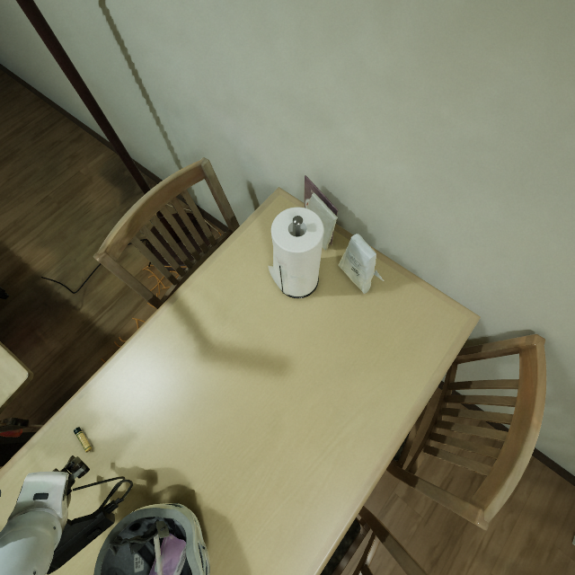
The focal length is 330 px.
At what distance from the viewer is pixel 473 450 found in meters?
0.866

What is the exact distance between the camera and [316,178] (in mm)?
971

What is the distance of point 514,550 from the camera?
1.370 metres

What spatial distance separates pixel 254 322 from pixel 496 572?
4.795ft

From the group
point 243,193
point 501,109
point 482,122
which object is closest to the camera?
point 501,109

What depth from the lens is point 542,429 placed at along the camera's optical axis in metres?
1.244

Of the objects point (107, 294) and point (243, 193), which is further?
point (107, 294)

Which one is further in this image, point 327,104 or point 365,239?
point 365,239

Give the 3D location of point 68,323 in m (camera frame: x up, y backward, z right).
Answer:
(-0.197, -1.798, -1.186)

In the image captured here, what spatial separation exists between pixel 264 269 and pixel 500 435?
0.759 metres

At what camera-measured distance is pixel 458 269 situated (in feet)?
2.851

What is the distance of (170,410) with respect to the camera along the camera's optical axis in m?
0.884

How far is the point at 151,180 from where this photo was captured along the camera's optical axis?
2.148 m

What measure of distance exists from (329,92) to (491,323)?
0.761 m

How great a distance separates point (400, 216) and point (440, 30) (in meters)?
0.425

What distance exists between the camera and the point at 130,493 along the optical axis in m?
0.814

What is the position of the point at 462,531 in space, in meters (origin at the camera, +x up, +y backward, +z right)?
(-1.028, -1.399, 0.737)
